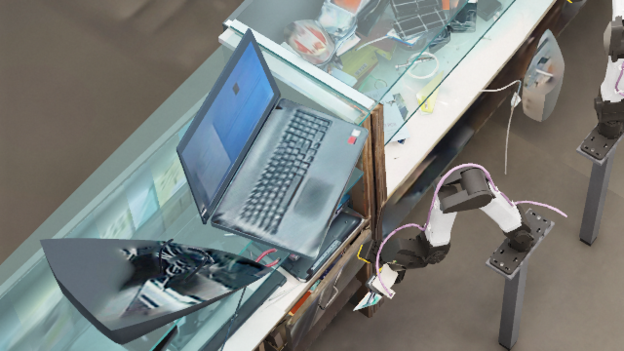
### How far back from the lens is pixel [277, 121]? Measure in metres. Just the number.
3.98

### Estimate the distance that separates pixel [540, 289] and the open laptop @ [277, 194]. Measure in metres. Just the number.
1.34

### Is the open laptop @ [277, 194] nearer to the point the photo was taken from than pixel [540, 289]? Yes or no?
Yes

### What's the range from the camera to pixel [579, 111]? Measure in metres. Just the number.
5.24

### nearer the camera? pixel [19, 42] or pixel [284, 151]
pixel [284, 151]

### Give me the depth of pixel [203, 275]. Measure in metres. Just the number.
3.74

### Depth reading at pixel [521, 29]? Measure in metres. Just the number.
4.68

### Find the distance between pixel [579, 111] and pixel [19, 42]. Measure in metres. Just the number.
1.89

